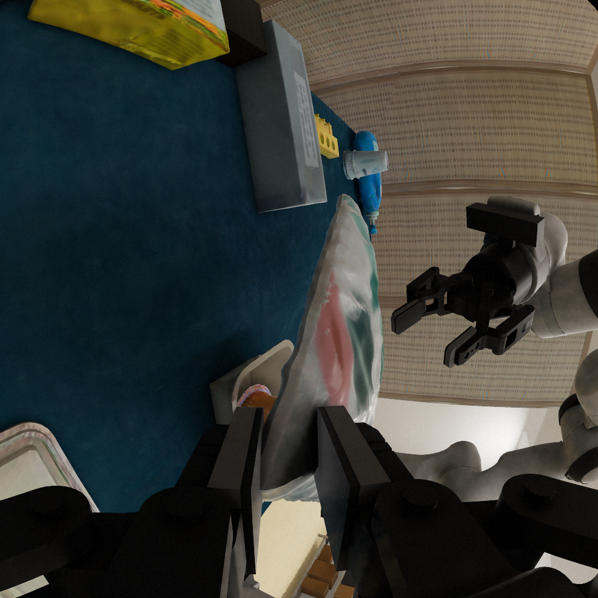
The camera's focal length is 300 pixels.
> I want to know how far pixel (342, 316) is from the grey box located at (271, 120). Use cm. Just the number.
29.2
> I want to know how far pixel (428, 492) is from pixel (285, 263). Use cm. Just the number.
40.1
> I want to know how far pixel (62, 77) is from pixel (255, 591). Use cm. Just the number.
65.2
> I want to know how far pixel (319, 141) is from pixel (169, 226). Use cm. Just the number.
35.9
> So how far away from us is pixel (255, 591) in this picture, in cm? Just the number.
31.2
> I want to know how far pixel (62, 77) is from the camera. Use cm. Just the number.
12.0
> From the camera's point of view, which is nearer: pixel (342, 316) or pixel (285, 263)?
pixel (342, 316)
